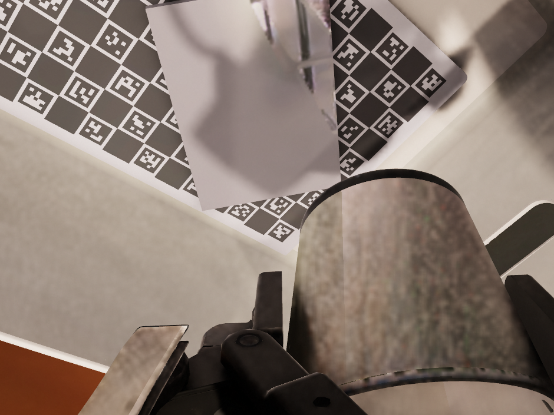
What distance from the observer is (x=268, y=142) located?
0.374 meters

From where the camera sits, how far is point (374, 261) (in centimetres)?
13.2

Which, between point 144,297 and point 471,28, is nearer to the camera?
point 144,297

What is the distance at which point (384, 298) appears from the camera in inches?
4.85

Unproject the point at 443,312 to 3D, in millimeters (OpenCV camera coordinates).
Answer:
(36, 23, 119)

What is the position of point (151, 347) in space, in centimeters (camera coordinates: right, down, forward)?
(-2.5, 2.7, 10.7)

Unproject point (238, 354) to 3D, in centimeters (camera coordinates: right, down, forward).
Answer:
(-0.8, 3.0, 11.2)

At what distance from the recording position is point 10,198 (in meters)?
0.301

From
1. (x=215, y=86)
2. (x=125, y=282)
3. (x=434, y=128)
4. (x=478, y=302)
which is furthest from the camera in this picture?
(x=434, y=128)

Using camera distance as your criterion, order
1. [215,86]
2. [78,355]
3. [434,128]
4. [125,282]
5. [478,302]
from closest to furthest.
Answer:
[478,302] < [78,355] < [125,282] < [215,86] < [434,128]

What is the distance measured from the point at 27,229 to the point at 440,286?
0.242 metres

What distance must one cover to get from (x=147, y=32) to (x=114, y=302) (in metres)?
0.158

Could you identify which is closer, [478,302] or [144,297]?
[478,302]

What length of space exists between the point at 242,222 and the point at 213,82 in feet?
0.402

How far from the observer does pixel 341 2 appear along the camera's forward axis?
32.7 centimetres

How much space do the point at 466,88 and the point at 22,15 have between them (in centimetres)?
28.7

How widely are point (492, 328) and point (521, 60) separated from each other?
0.311 m

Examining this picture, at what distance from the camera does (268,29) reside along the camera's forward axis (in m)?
0.326

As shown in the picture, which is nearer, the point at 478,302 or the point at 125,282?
the point at 478,302

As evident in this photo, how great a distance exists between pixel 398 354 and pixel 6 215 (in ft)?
0.814

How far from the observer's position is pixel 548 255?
0.309 meters

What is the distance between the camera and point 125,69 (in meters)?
0.336

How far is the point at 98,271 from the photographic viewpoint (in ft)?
1.013
